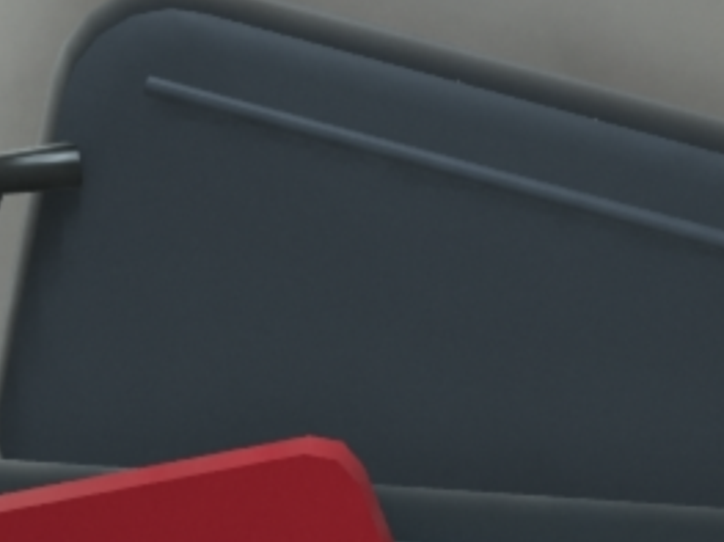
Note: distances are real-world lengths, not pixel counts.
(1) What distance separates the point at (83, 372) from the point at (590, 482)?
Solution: Measured point to point, the point at (83, 372) and the point at (590, 482) are 3.6 cm apart.
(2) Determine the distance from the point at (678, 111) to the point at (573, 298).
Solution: distance from the point at (678, 111) to the point at (573, 298) is roughly 1.7 cm
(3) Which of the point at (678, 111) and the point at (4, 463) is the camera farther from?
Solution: Comparing how far the point at (678, 111) and the point at (4, 463) are from the camera, the farther is the point at (678, 111).
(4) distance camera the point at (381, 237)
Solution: From the lens, the point at (381, 237) is about 12.4 cm away.
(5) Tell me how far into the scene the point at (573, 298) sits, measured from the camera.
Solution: Seen from the camera, the point at (573, 298) lies at a depth of 12.4 cm.
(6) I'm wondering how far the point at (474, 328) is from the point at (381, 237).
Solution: The straight-line distance between the point at (381, 237) and the point at (474, 328) is 0.9 cm.
